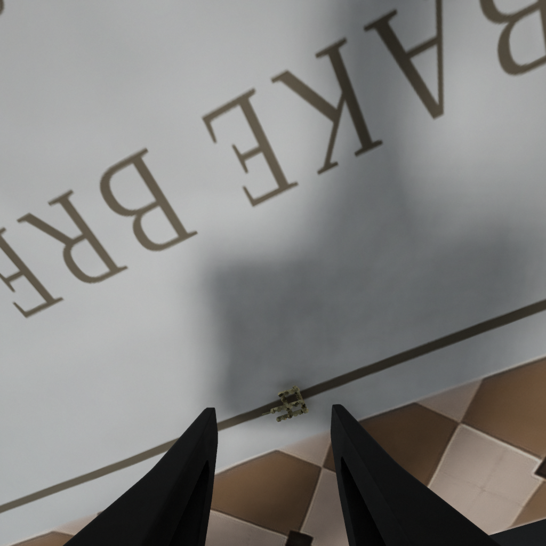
Query: How far do I shift left or right to line up with the earring at (288, 408)?
Result: 0.006 m to the right
Query: the surface at (284, 391) less than 0.031 m from the end effector fingertips
(Y/N)
Result: Y
Query: The earring at (288, 408) — how far ahead of the fingertips along the approach axis?
Result: approx. 0.015 m
Query: Quick one: fingertip distance to the surface at (282, 419)?
Result: approx. 0.021 m
